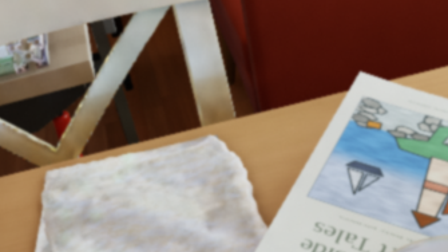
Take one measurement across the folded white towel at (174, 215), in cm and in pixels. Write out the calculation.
Physical span ~ 16.5 cm
Opposite edges: (36, 246), (254, 198)
Span in the image = sqrt((254 - 36)**2 + (246 - 198)**2) = 223 px
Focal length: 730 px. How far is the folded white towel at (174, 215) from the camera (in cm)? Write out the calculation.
Depth = focal length * physical span / span in the image = 730 * 16.5 / 223 = 54.0 cm
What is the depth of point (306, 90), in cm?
136.9
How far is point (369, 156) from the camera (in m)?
0.496
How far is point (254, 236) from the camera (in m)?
0.501
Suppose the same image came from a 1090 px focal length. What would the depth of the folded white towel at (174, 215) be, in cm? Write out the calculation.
Depth = focal length * physical span / span in the image = 1090 * 16.5 / 223 = 80.7 cm
